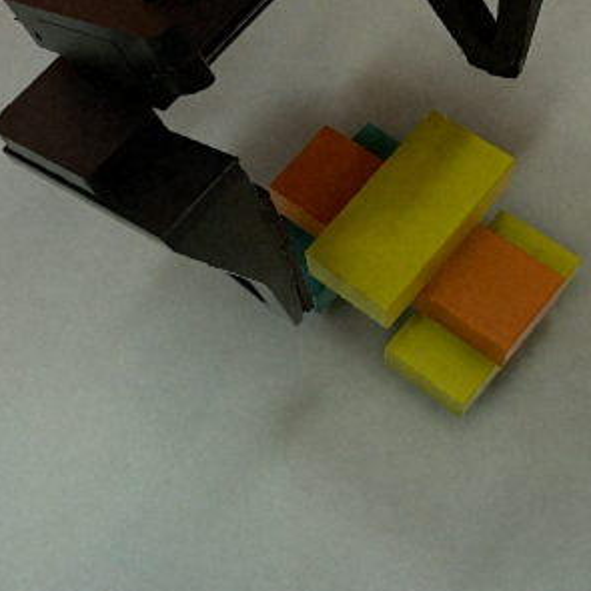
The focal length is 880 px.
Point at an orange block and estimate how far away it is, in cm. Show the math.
Location: (493, 301)
Edges: (444, 261), (535, 324)
Apparent size = √((535 - 444)² + (324 - 261)²) = 111 px
Physical size ≈ 3.1 cm
Depth = focal length × physical size / apparent size = 880 × 3.1 / 111 = 24.6 cm
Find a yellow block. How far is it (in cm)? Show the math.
Location: (437, 215)
Edges: (341, 296), (477, 136)
Apparent size = √((477 - 341)² + (296 - 136)²) = 210 px
Physical size ≈ 6.1 cm
Depth = focal length × physical size / apparent size = 880 × 6.1 / 210 = 25.6 cm
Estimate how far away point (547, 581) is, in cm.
24.6
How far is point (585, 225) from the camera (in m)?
0.28
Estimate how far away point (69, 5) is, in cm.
16.7
